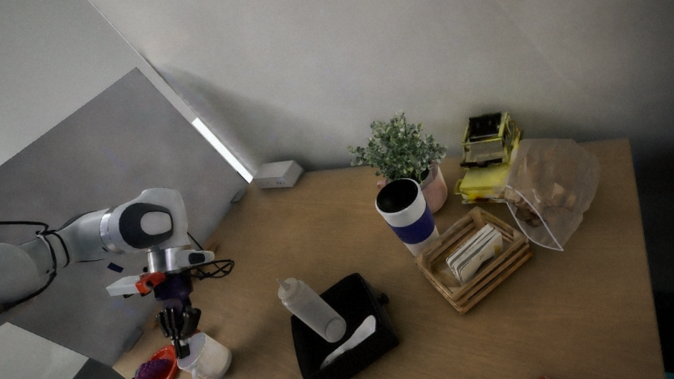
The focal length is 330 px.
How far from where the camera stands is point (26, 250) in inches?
21.70

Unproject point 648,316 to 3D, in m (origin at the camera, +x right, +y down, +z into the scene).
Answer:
(0.415, 0.169, 0.430)

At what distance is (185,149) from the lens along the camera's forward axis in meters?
1.19

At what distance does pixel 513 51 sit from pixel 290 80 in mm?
551

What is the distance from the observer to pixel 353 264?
76.1 centimetres

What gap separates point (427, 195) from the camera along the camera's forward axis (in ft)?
2.27

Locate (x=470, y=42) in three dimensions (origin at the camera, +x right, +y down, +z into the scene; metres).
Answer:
(0.265, -0.291, 0.642)

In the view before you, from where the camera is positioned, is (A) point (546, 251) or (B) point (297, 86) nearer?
(A) point (546, 251)

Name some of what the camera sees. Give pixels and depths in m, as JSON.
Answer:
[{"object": "clear plastic bag", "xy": [551, 204], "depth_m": 0.518}, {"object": "grey box", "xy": [262, 179], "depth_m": 1.191}, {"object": "green potted plant", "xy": [406, 168], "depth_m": 0.690}, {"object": "white travel cup", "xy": [410, 223], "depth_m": 0.590}, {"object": "book", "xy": [484, 253], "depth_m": 0.514}, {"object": "white mug", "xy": [216, 364], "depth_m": 0.704}]

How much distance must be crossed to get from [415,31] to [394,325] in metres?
0.58

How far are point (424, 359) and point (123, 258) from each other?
3.007ft

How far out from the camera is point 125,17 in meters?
0.99

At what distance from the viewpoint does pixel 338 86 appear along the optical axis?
86.1cm

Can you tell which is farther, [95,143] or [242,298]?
[95,143]

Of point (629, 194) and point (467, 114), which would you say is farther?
point (467, 114)

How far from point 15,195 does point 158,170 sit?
1.126 feet

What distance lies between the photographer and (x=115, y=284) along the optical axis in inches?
26.42

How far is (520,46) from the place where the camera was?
611 mm
